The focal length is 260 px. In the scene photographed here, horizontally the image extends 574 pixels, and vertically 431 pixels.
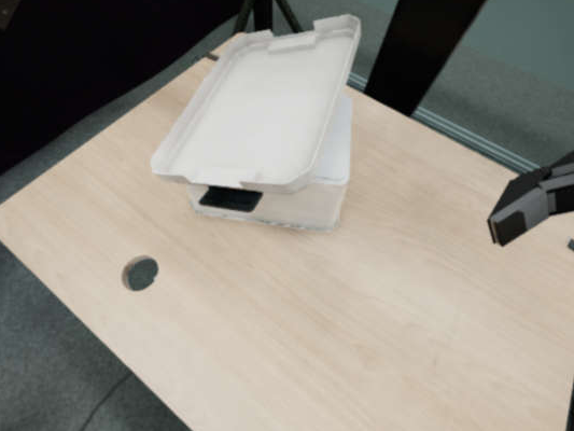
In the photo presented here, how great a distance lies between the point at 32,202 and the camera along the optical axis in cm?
41.0

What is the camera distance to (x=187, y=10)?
1.38 metres

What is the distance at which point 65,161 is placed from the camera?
44.1 centimetres

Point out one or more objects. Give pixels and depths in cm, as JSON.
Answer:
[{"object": "white box lid", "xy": [250, 129], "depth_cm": 28.1}]

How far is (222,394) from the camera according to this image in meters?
0.33

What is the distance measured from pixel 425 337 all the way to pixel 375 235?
15.1 centimetres

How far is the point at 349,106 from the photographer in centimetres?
34.8

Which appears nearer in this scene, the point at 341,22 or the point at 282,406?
the point at 341,22

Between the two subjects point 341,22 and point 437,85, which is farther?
point 437,85

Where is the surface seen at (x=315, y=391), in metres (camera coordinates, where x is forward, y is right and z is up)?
(0.332, 0.034, -0.213)

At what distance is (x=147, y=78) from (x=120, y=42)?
198 mm

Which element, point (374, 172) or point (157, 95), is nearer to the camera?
point (374, 172)

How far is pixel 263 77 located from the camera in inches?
12.78

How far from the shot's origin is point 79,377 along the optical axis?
0.87m

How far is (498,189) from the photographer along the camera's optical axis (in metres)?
0.46

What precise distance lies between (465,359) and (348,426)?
0.17 metres

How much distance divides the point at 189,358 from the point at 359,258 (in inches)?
10.40

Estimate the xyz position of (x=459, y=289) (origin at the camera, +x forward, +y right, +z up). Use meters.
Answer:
(0.386, 0.252, -0.106)
